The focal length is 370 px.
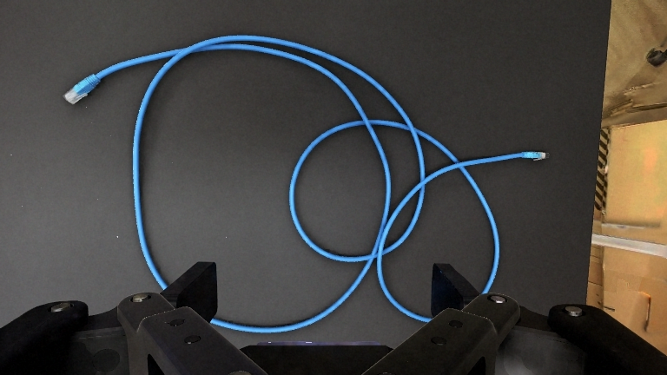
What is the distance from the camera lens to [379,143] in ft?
1.630

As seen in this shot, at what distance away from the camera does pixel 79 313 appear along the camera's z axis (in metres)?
0.097

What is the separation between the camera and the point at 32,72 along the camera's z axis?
40.9cm

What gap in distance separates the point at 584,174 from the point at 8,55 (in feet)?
2.591

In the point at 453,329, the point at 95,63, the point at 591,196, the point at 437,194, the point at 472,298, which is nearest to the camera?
the point at 453,329

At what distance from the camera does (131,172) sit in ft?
1.432

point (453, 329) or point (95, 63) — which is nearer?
point (453, 329)

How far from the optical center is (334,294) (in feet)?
1.652

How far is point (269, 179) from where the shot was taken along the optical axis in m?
0.477

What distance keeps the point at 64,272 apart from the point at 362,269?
1.165ft

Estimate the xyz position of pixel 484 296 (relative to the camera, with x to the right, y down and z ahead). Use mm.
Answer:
(43, 31, 108)

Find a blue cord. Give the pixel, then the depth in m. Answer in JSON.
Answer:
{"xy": [94, 80], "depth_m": 0.412}

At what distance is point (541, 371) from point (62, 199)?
1.583 ft

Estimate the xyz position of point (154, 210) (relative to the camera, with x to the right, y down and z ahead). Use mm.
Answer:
(-213, 27, 444)

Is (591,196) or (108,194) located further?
(591,196)

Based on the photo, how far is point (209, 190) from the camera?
459 mm

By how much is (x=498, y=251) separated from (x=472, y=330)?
20.63 inches

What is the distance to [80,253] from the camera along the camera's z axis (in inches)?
16.78
